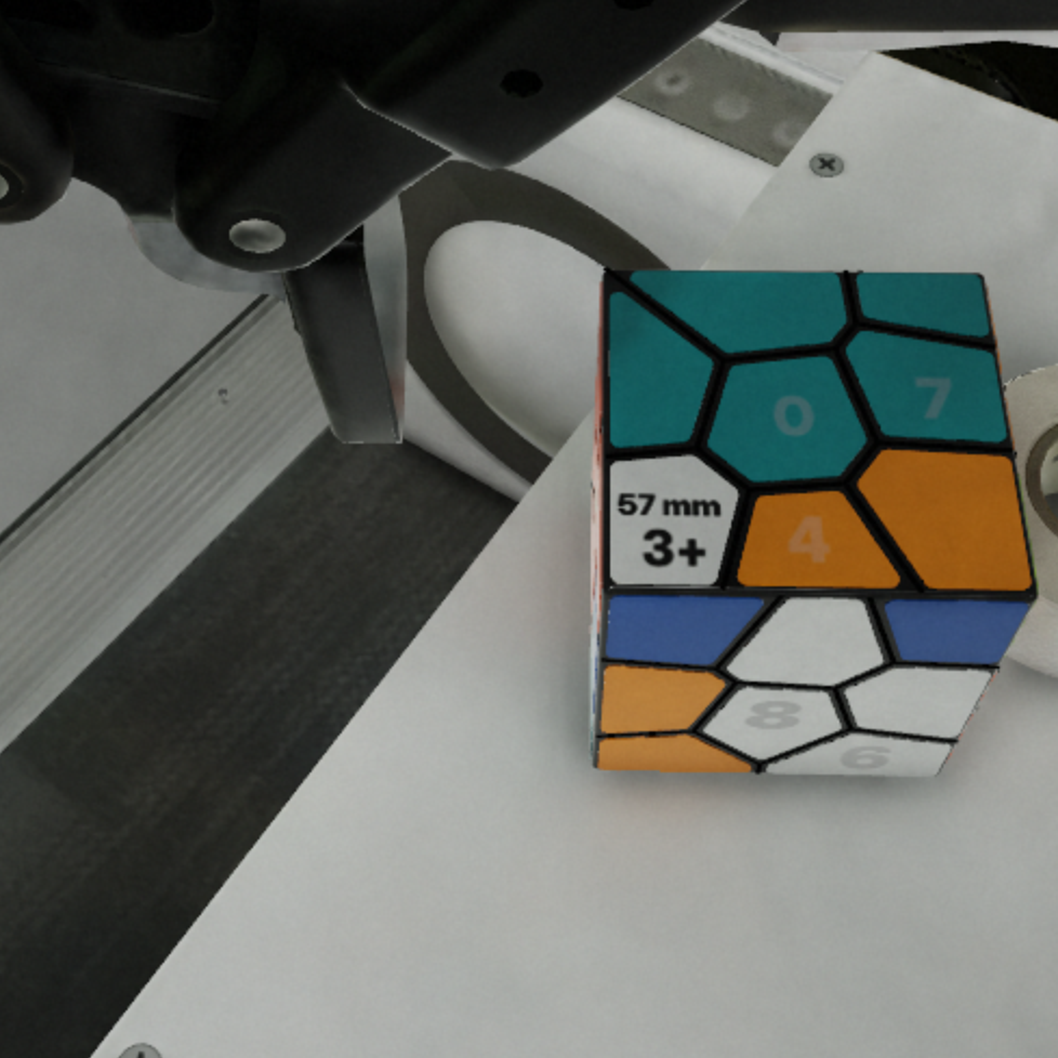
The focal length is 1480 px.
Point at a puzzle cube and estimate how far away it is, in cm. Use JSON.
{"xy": [738, 626], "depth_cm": 20.1}
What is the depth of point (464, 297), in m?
0.99
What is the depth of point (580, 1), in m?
0.08
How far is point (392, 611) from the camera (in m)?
1.20
